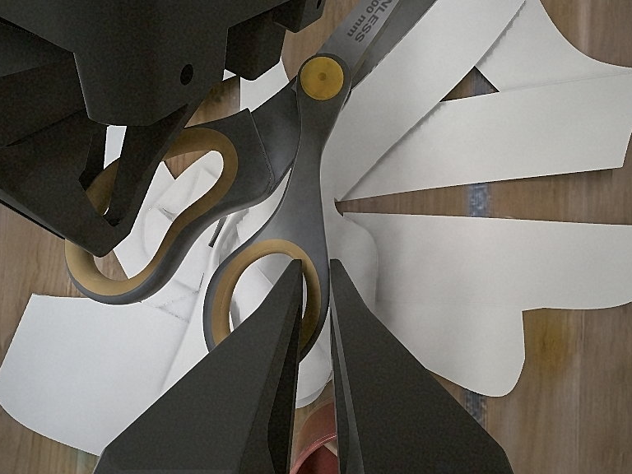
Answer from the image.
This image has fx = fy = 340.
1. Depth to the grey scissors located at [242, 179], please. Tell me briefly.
It's roughly 4.5 inches from the lens.
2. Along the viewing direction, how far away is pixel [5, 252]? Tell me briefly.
I'd say 12.7 inches.
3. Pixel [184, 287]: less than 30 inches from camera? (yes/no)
Yes.
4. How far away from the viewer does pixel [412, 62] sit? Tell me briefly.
It's roughly 12.0 inches from the lens.
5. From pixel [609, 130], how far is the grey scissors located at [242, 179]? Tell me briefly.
About 13.5 inches apart.
